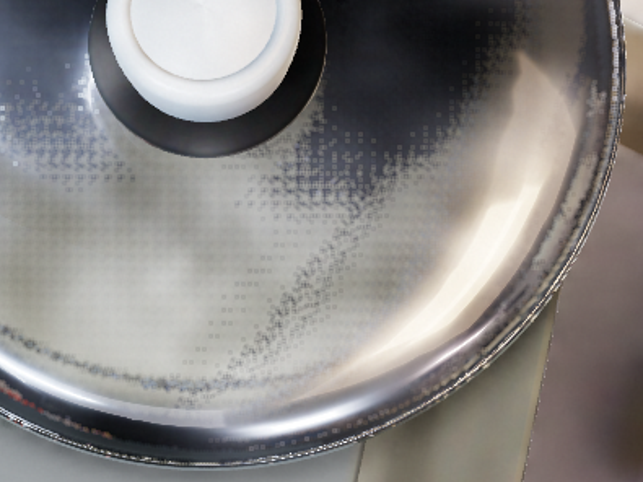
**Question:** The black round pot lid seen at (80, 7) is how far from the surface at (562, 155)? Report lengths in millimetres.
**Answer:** 70

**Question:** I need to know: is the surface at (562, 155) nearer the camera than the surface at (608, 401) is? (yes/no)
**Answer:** yes

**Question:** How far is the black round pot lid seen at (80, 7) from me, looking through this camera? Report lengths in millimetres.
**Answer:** 554

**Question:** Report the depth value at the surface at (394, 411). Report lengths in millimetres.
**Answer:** 545

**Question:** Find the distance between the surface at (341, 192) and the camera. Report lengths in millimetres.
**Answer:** 546

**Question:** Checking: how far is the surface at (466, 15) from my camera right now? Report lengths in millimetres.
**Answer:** 554

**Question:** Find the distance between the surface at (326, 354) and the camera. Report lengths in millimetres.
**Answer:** 542

